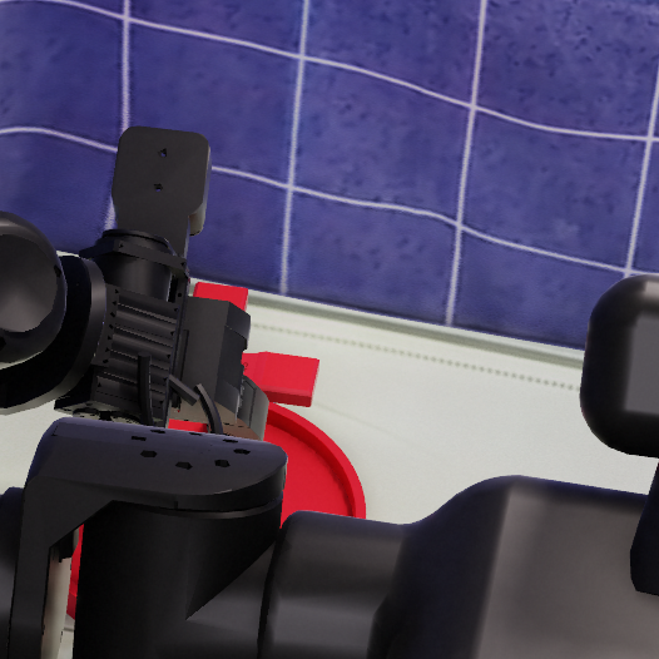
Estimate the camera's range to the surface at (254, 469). roughly 1.92 meters
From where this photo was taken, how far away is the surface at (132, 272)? roughly 2.20 meters
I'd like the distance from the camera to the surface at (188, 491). roughly 1.90 meters
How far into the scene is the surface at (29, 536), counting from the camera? roughly 1.91 meters
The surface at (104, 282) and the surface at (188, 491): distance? roughly 0.32 meters
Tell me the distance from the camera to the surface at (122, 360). roughly 2.19 meters
